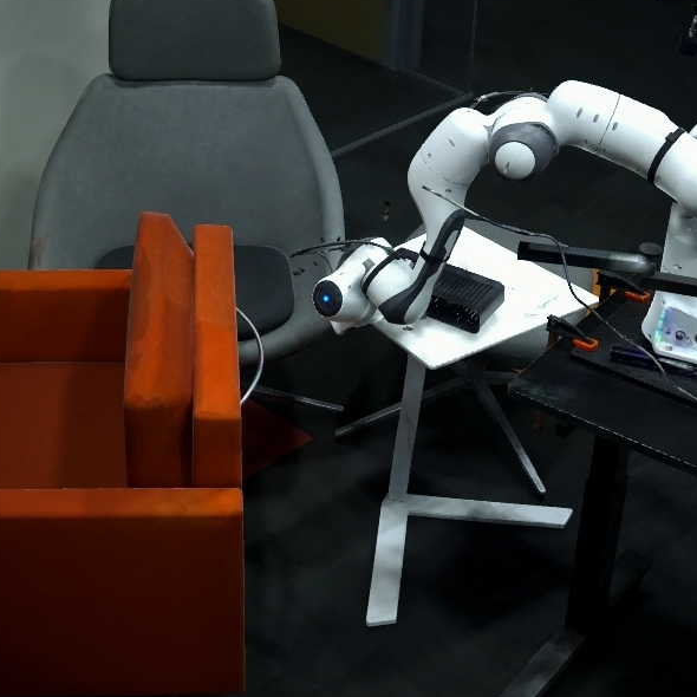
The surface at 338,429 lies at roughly 3.98 m from the camera.
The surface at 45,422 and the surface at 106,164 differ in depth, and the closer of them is the surface at 45,422.
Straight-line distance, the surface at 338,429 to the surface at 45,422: 0.92 m.
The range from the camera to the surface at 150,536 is 2.79 m.
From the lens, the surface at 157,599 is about 2.87 m away.
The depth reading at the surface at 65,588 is 2.84 m.
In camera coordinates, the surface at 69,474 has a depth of 3.14 m.
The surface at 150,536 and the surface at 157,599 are 0.15 m apart.
